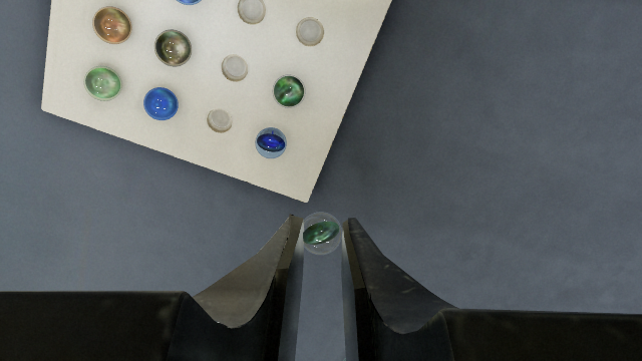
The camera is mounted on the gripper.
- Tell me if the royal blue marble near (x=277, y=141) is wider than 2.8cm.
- no
